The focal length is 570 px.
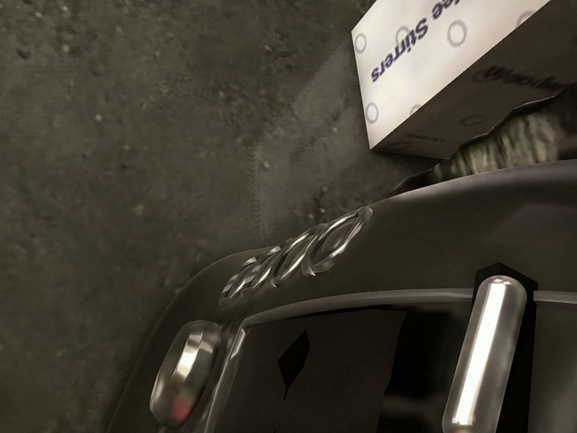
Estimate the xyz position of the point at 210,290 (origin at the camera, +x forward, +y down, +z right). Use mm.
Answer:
(178, 23, -24)

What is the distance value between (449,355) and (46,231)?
6.30 inches

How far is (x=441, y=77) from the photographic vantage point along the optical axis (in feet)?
0.75

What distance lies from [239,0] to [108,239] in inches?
5.35

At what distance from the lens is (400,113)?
0.25m

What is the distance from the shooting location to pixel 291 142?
0.26 meters

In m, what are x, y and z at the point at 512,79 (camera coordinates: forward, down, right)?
(0.226, -0.055, 0.089)

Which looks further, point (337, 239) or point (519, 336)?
point (337, 239)

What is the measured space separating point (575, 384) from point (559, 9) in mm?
155

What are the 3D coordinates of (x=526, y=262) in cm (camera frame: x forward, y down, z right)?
(8.6, 0.7, 3.6)

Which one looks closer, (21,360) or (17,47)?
(21,360)

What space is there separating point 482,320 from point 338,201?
18.4 cm

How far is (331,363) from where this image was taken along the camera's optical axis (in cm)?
9.7

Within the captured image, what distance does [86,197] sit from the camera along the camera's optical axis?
21.0 centimetres

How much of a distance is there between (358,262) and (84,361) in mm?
122

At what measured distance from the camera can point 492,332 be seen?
7.3 cm

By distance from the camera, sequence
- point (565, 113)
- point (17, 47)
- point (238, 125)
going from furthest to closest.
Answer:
point (238, 125)
point (17, 47)
point (565, 113)

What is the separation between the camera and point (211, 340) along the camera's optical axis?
133 millimetres

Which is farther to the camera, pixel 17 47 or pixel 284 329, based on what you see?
pixel 17 47

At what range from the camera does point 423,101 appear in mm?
239

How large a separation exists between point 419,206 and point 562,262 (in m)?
0.03

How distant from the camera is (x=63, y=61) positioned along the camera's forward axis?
224mm

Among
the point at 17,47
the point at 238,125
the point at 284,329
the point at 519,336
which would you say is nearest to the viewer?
the point at 519,336
